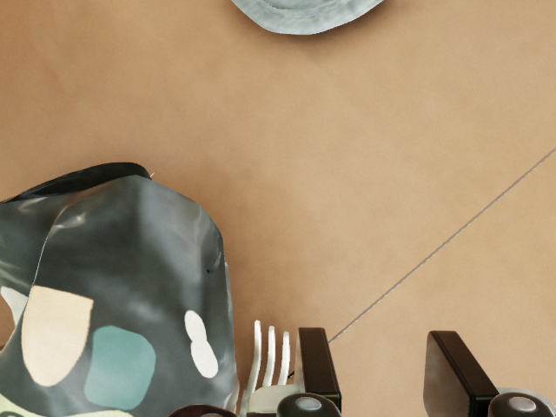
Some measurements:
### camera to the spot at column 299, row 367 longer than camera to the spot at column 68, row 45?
no

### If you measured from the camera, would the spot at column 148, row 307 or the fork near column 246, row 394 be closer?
the spot at column 148, row 307

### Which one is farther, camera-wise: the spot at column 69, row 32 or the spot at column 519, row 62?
the spot at column 69, row 32

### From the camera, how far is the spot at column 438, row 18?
~22.9 centimeters

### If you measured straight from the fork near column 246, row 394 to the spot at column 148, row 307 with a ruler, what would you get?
~7.3 centimeters

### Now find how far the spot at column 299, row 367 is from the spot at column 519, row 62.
~13.4 centimeters

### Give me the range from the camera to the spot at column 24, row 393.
~20.1 centimeters

